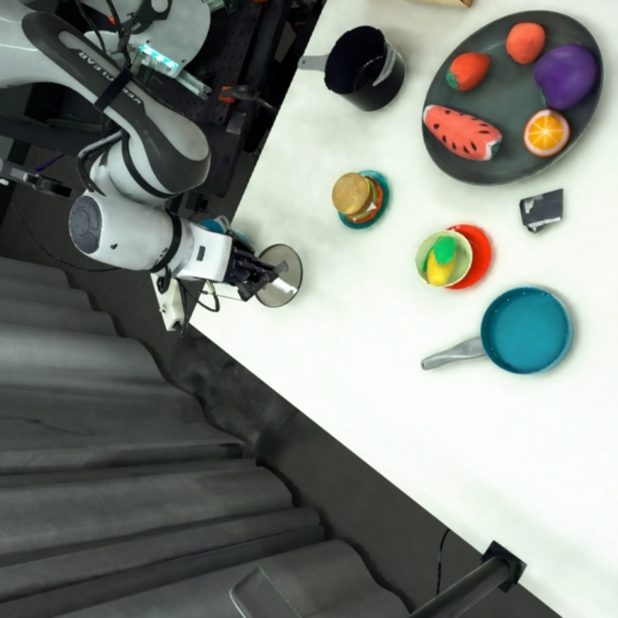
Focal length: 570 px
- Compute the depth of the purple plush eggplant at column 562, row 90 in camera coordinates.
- Around 0.718 metres.
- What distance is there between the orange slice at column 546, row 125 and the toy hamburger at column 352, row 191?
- Around 0.288 metres.
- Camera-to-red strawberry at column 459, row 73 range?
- Around 0.822 metres.
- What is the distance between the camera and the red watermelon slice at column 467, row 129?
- Around 0.791 metres.
